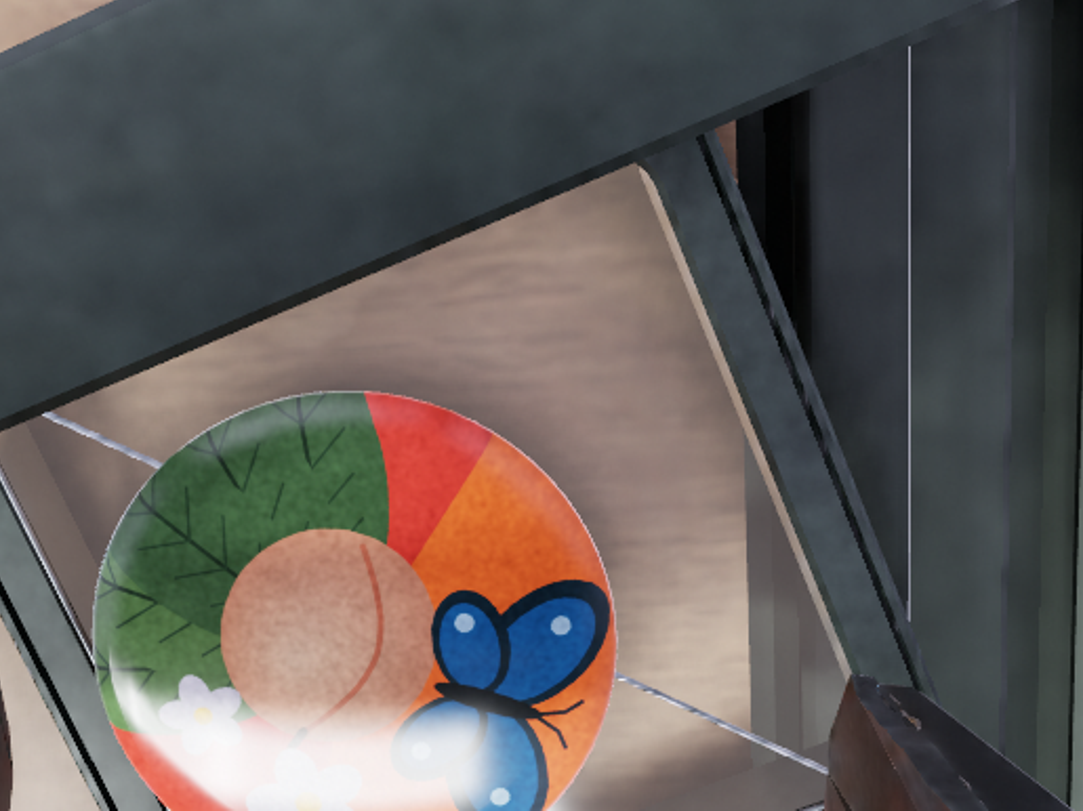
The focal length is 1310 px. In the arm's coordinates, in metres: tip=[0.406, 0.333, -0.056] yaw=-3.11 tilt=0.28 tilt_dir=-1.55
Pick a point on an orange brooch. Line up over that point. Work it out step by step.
Orange brooch: pixel (327, 568)
Spot straight below the gripper: (425, 682)
Offset right in the image ≈ -0.008 m
Offset up in the image ≈ 0.009 m
Image right, in the arm's axes = (cos(yaw), sin(yaw)) = (cos(-3.11), sin(-3.11)) = (-1.000, -0.032)
Image up, in the arm's axes = (-sin(yaw), cos(yaw)) = (0.032, -1.000)
Move = offset right · image right + offset up · image up = -0.008 · (-1.000, -0.032) + 0.009 · (0.032, -1.000) = (0.008, -0.009) m
New position = tip + move = (0.406, 0.333) + (0.008, -0.009) = (0.414, 0.324) m
Distance to move = √(0.008² + (-0.009)²) = 0.012 m
Lined up before moving (within 0.02 m)? 0.012 < 0.02, so yes
